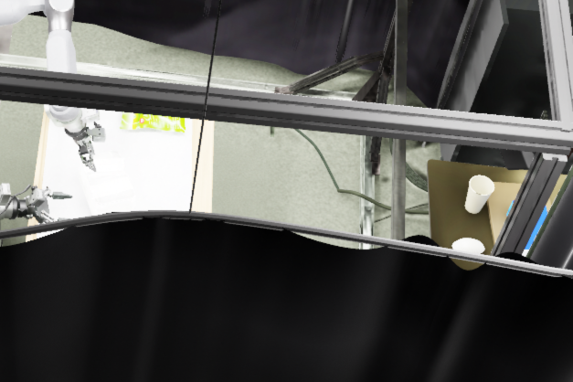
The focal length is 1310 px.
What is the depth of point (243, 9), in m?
5.507
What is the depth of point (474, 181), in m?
4.323
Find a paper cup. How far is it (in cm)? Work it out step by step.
Location: (480, 194)
Opposite edges: (476, 213), (483, 176)
Span in the image = √((483 - 476)² + (213 - 176)²) = 38 px
Physical span ≈ 13.2 cm
Depth = focal length × physical span / span in the image = 1310 × 13.2 / 38 = 455.1 cm
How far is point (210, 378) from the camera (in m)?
2.760
